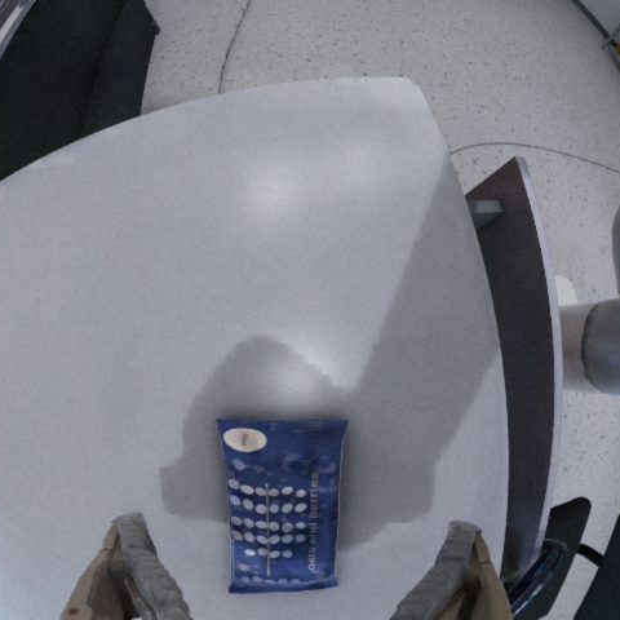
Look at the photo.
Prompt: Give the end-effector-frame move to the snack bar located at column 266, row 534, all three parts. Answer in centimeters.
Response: left 1.6, down 0.7, forward 1.1

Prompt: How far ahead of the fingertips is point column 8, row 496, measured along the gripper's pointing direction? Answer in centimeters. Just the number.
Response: 2.6

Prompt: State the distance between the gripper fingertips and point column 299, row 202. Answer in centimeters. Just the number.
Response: 17.5

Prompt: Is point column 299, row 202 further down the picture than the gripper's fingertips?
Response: no

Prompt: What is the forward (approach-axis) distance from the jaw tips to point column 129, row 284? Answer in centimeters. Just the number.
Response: 2.1

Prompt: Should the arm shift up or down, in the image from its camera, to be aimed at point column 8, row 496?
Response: down

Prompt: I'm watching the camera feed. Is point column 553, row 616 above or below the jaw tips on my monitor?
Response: below

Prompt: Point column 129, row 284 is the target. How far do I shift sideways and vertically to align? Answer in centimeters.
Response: left 9.7, up 12.8

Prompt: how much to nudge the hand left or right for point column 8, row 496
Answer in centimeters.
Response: left 23.6

